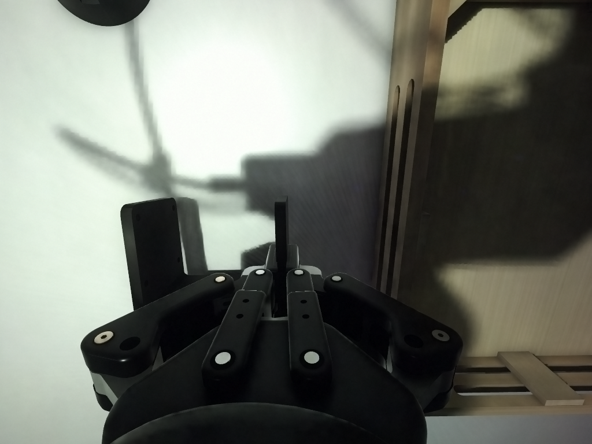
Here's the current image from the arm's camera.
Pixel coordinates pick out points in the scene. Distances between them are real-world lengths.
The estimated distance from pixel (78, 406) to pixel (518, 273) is 43.1 cm.
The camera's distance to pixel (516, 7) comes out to 16.8 cm.
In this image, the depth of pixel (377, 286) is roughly 21.3 cm.
